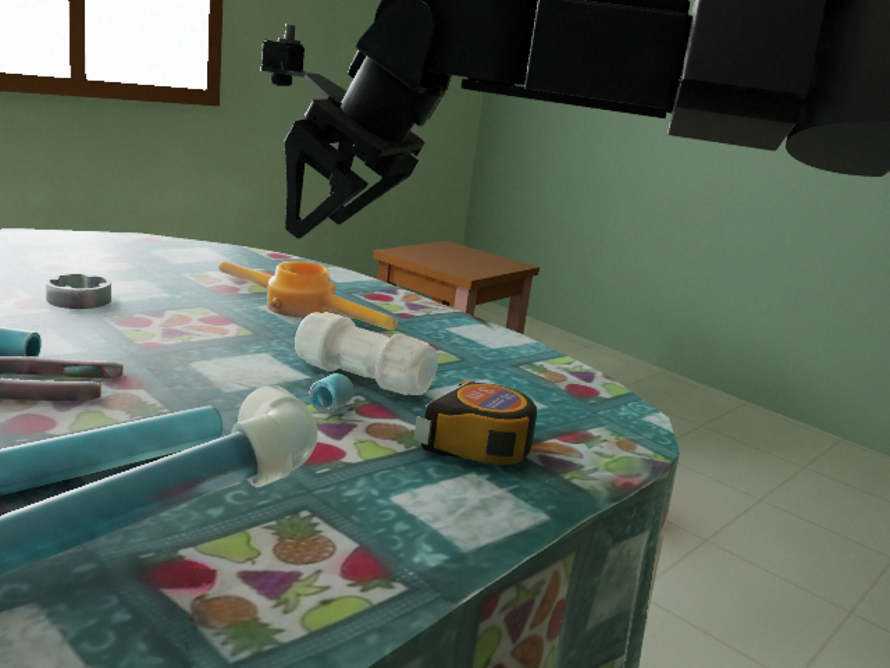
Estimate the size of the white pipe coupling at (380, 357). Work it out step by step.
Actual size ≈ 10.4 cm
Endpoints: (296, 332), (435, 374)
Apparent size = √((435 − 296)² + (374 − 332)²) = 145 px
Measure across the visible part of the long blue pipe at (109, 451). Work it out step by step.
Actual size ≈ 2.1 cm
Endpoints: (104, 427), (113, 467)
Apparent size = √((113 − 104)² + (467 − 427)²) = 41 px
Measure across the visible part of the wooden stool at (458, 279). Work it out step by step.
Actual size ≈ 48.7 cm
Endpoints: (374, 255), (528, 299)
Apparent size = √((528 − 374)² + (299 − 255)²) = 160 px
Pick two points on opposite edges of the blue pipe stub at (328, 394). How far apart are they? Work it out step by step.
Actual size ≈ 2.8 cm
Endpoints: (311, 403), (351, 383)
Apparent size = √((351 − 311)² + (403 − 383)²) = 45 px
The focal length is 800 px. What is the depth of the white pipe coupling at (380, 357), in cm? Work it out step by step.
Distance from the camera = focal length × actual size ÷ apparent size = 800 × 10.4 ÷ 145 = 57.4 cm
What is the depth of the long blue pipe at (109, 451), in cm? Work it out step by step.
Distance from the camera = focal length × actual size ÷ apparent size = 800 × 2.1 ÷ 41 = 41.0 cm
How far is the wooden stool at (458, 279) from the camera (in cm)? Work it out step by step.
Distance from the camera = focal length × actual size ÷ apparent size = 800 × 48.7 ÷ 160 = 243.5 cm
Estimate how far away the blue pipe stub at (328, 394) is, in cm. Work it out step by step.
Distance from the camera = focal length × actual size ÷ apparent size = 800 × 2.8 ÷ 45 = 49.8 cm
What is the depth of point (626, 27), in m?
0.53
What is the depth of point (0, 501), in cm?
37.4
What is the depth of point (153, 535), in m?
0.36
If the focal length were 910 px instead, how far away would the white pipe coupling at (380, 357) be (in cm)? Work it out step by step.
Distance from the camera = focal length × actual size ÷ apparent size = 910 × 10.4 ÷ 145 = 65.3 cm
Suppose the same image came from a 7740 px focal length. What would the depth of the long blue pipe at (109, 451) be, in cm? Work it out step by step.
Distance from the camera = focal length × actual size ÷ apparent size = 7740 × 2.1 ÷ 41 = 396.4 cm
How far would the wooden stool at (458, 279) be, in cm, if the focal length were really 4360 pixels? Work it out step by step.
Distance from the camera = focal length × actual size ÷ apparent size = 4360 × 48.7 ÷ 160 = 1327.1 cm
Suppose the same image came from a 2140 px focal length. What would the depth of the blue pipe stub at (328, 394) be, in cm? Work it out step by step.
Distance from the camera = focal length × actual size ÷ apparent size = 2140 × 2.8 ÷ 45 = 133.2 cm
